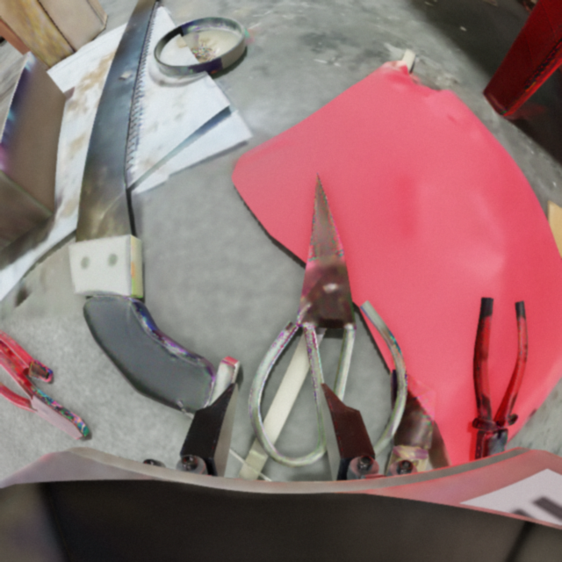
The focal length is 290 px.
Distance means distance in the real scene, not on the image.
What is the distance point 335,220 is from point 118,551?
222mm

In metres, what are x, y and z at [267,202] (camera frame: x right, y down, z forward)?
(-0.011, -0.061, 0.222)

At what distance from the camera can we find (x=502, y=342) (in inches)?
7.93

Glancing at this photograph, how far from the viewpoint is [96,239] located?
205 mm

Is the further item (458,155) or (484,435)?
(458,155)

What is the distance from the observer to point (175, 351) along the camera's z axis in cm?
19.4

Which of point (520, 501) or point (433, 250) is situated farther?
point (433, 250)

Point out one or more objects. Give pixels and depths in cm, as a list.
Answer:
- shears (327, 289): 20.3 cm
- pale strip (281, 409): 20.3 cm
- red handled pliers (52, 415): 19.3 cm
- hand saw (133, 353): 19.3 cm

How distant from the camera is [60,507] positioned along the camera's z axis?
0.49 inches

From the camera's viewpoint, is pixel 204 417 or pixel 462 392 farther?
pixel 462 392

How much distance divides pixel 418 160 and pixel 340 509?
0.267 meters

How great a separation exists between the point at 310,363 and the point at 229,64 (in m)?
0.303

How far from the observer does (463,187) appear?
215 mm

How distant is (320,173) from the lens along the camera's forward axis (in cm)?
22.4

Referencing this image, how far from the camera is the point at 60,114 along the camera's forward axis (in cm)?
23.3

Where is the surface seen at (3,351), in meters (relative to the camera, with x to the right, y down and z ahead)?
(-0.296, 0.075, 0.203)

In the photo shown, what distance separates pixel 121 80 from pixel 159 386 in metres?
0.322

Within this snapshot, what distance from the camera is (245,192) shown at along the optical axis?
0.224 meters
